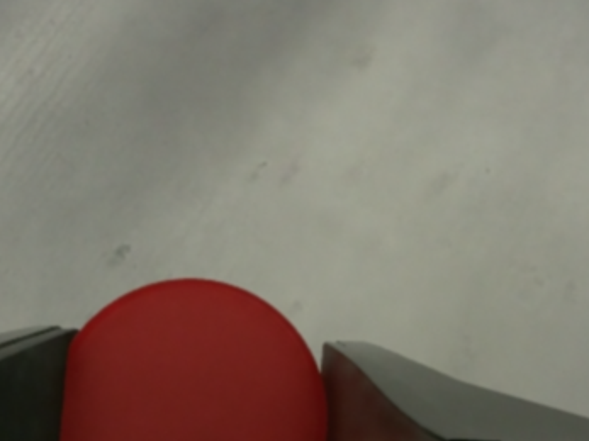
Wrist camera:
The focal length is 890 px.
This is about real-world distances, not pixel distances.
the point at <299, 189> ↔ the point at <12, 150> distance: 84 mm
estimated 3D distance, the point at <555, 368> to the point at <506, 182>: 54 mm
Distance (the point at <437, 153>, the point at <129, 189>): 89 mm
